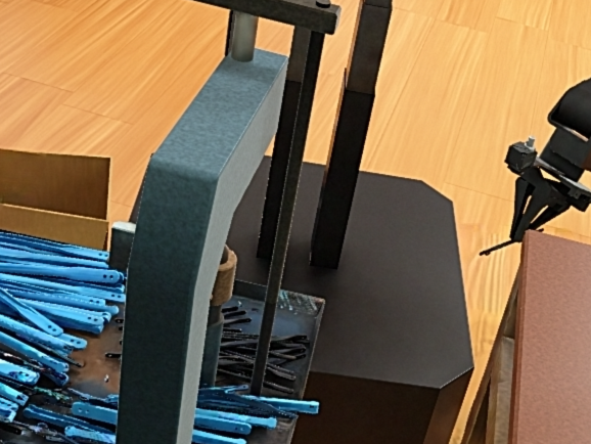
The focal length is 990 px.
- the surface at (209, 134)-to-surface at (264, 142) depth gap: 3.7 inches
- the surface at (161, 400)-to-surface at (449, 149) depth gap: 79.4 inches
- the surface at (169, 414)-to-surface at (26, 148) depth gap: 67.4 inches
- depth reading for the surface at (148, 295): 23.8 inches
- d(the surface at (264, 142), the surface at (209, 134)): 3.9 inches
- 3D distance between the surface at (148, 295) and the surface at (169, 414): 3.8 inches
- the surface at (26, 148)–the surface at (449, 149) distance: 42.8 inches
